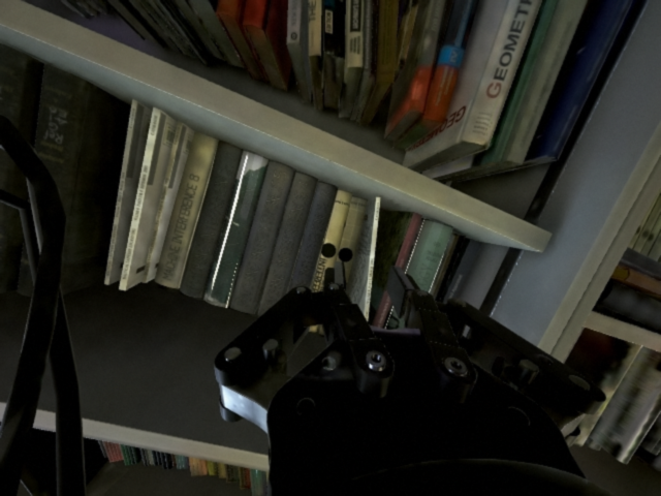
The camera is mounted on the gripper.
From where the camera sits, does the point at (306, 98) lie nearer than the cream volume near (189, 200)?
1. Yes 2. No
Answer: 2
From where the camera sits, does the point at (353, 412) lie nearer than the white journal near (165, 130)?
1. No 2. Yes
Answer: 2
From where the camera sits, does the point at (336, 73) lie nearer than the point at (76, 214)?
1. Yes 2. No
Answer: 2
From where the camera sits, does the point at (259, 88) lie nearer than the dark green book near (230, 254)?
1. Yes 2. No
Answer: 2
